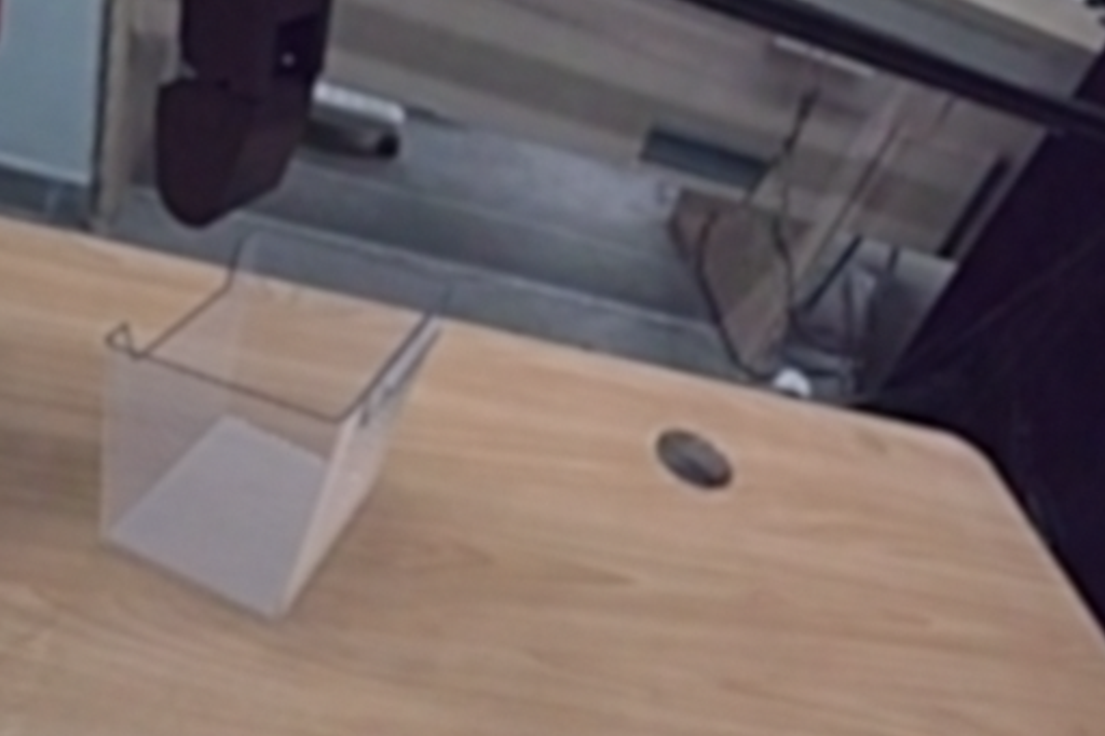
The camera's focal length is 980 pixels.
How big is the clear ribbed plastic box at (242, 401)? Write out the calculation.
Actual span: about 14.7 cm
Opposite edges: (165, 574), (315, 239)
Span in the image = sqrt((315 - 165)^2 + (574 - 239)^2) = 367 px
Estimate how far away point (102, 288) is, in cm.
50.3
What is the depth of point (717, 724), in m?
0.421
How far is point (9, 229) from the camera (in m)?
0.514
